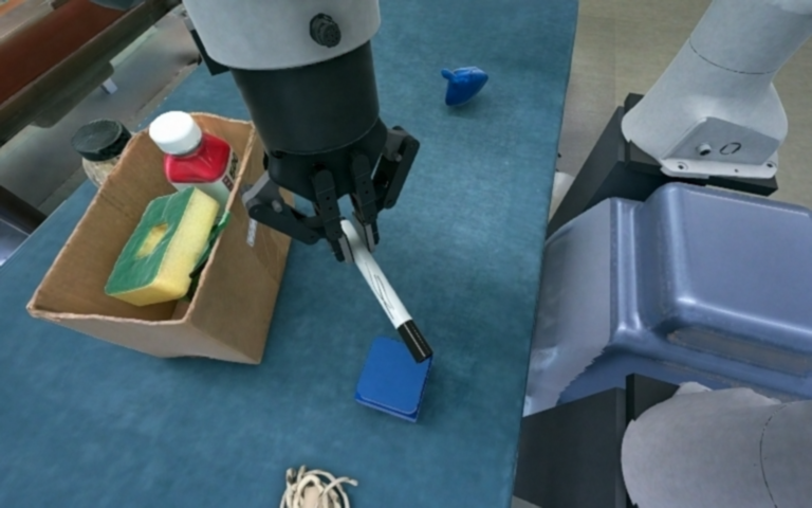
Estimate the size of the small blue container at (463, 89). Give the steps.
Actual size ≈ 6.7 cm
Edges: (446, 87), (484, 84)
Size in pixels = √((484 − 446)² + (87 − 84)²) = 38 px
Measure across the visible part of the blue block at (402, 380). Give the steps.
Actual size ≈ 6.6 cm
Edges: (363, 366), (424, 388)
Size in pixels = √((424 − 363)² + (388 − 366)²) = 65 px
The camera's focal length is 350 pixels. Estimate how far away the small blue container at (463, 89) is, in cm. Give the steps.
Depth = focal length × actual size ÷ size in pixels = 350 × 6.7 ÷ 38 = 61.7 cm
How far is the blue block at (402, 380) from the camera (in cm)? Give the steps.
Depth = focal length × actual size ÷ size in pixels = 350 × 6.6 ÷ 65 = 35.5 cm
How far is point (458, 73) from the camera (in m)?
0.556
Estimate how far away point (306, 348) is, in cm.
41.4
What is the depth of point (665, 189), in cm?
50.1
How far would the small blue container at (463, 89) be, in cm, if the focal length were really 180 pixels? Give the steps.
Depth = focal length × actual size ÷ size in pixels = 180 × 6.7 ÷ 38 = 31.7 cm
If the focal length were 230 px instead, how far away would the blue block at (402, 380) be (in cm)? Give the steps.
Depth = focal length × actual size ÷ size in pixels = 230 × 6.6 ÷ 65 = 23.4 cm
